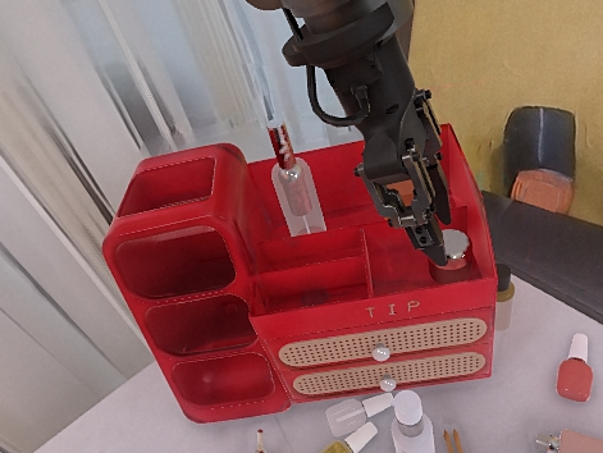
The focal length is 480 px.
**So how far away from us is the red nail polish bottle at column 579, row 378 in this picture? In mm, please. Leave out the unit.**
470

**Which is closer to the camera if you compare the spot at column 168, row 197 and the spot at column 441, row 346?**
spot at column 441, row 346

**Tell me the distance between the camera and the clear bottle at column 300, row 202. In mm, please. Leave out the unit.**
477

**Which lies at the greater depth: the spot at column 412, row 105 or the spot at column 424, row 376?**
spot at column 424, row 376

